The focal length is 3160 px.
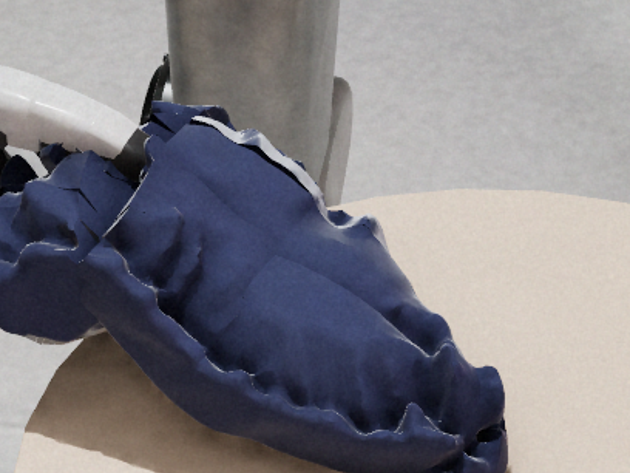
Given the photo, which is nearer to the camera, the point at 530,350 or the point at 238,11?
the point at 530,350

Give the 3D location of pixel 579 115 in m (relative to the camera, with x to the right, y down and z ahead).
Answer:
(0.176, -0.081, 2.105)

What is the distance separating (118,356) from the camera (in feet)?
3.931

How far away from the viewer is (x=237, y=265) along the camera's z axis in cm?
112.3

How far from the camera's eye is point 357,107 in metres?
2.121

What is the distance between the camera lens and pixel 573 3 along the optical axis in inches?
87.05

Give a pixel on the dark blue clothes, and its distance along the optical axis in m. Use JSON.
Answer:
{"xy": [220, 286], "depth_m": 1.122}

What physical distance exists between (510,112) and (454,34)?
0.100 m

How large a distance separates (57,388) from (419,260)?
0.155 meters

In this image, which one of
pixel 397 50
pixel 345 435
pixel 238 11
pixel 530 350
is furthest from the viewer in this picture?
pixel 397 50

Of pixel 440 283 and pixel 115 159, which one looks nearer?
pixel 115 159

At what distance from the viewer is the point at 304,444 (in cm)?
112.3

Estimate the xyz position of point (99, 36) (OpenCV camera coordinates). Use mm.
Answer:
(-150, -140, 2202)

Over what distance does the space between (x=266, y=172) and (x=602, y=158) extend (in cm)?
93.8

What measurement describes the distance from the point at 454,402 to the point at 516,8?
1.126m

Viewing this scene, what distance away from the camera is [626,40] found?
2.172 m

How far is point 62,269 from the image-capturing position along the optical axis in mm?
1122

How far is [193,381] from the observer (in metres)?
1.118
